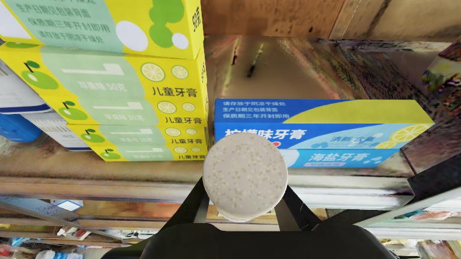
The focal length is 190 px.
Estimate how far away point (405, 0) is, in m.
0.412
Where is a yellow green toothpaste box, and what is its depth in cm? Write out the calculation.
Position in the image: (119, 113)
Edges: (58, 113), (208, 106)
Apparent size = √((208 − 58)² + (113 − 106)²) = 150 px
Real size ≈ 14.8 cm
Distance from the camera = focal length × real size ÷ apparent size = 190 × 14.8 ÷ 150 = 18.7 cm
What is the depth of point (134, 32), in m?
0.117
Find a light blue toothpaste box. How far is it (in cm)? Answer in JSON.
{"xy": [335, 159], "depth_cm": 24.2}
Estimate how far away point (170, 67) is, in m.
0.134
